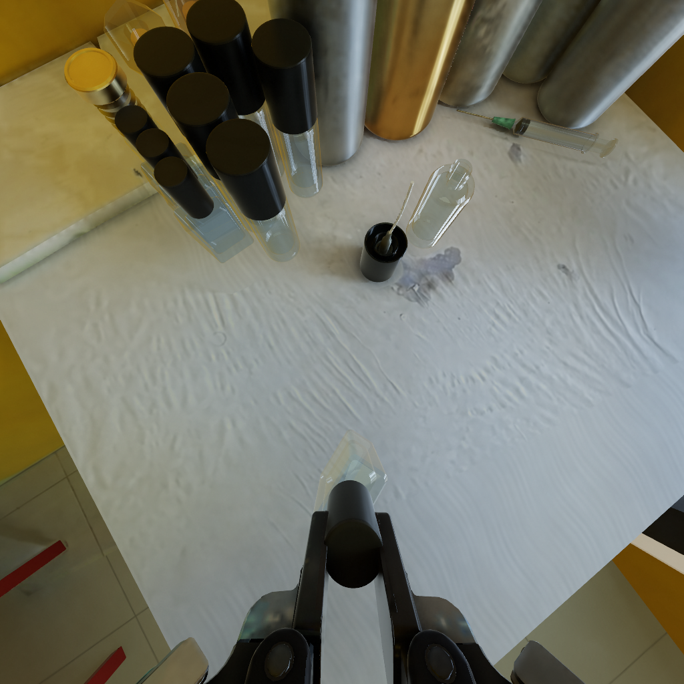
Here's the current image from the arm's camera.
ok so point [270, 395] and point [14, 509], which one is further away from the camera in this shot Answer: point [14, 509]
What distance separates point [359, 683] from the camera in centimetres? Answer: 16.6 centimeters
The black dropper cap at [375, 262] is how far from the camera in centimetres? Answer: 17.1 centimeters
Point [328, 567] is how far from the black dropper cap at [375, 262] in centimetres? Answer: 16.5 centimeters
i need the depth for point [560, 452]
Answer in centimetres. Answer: 18.8 centimeters
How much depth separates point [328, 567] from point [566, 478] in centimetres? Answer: 11.5 centimeters
